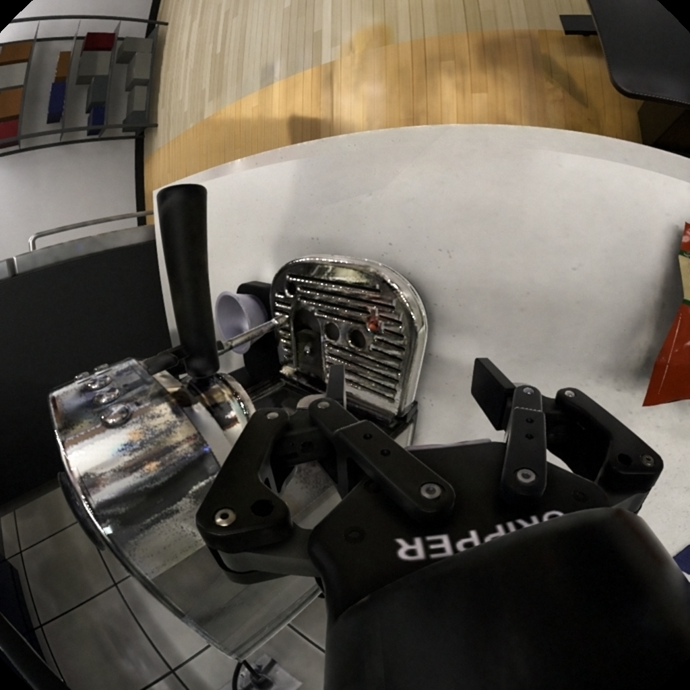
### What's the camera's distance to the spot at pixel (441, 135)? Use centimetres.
It's 22.8 cm away.

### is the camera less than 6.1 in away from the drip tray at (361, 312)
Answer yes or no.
no

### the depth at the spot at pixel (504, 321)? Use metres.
It's 0.252 m away.

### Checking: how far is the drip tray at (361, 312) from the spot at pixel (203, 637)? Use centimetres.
That's roughly 30.4 cm.

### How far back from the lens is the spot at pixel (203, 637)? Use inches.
The depth is 5.7 in.

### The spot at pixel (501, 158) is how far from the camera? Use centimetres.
20.6 cm.

